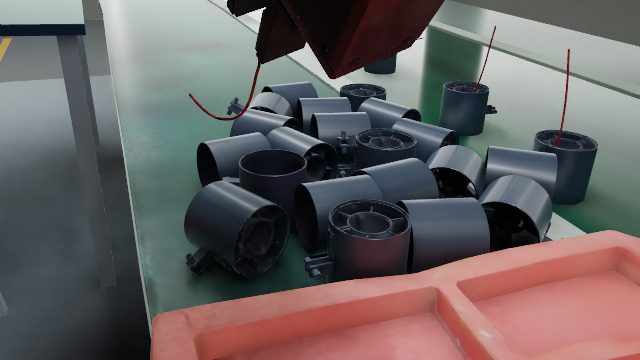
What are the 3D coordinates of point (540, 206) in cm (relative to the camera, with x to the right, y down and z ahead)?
(15.8, 1.9, 38.9)

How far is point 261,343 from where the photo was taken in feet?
0.98

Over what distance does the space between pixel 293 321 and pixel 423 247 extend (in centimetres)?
10.3

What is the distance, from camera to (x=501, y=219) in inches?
16.28

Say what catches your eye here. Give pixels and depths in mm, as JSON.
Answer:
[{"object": "grey fan housing", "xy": [224, 223], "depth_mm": 357}]

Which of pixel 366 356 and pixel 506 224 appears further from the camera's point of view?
pixel 506 224

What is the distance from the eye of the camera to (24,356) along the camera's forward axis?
1.24 metres

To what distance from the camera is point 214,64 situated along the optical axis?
92.9cm

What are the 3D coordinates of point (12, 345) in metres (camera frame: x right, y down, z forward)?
(-0.718, 0.386, 1.269)

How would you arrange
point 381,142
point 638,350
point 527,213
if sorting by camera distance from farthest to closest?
point 381,142 > point 527,213 > point 638,350

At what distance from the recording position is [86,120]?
1.28 metres

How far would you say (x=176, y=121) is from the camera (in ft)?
2.18

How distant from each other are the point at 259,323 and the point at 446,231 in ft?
0.45

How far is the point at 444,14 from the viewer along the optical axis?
1.53 m

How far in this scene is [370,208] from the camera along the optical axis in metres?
0.38

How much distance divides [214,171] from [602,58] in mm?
887

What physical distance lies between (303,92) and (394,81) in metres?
0.28

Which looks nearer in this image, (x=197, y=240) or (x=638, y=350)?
(x=638, y=350)
